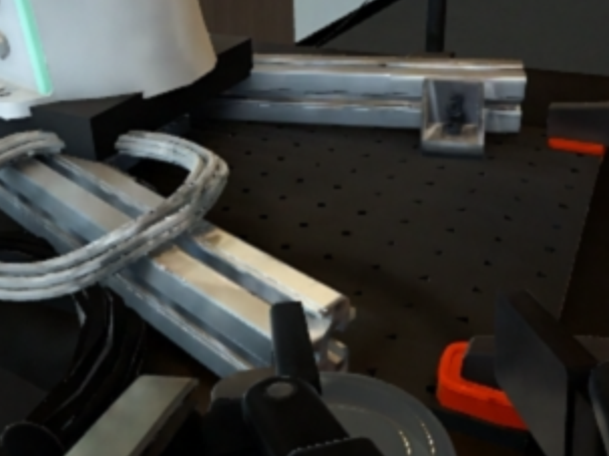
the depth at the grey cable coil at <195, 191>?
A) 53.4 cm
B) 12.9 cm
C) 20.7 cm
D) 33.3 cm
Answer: D
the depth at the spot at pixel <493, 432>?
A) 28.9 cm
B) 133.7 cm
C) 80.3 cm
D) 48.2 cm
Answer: A
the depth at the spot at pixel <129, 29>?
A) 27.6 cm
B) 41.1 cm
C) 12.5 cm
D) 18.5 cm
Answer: B
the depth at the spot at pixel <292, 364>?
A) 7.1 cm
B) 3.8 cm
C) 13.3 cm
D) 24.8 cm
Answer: C
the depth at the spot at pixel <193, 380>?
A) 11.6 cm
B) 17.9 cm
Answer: A
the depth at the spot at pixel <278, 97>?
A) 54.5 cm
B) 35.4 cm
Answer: A
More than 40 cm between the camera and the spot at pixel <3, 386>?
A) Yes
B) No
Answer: B
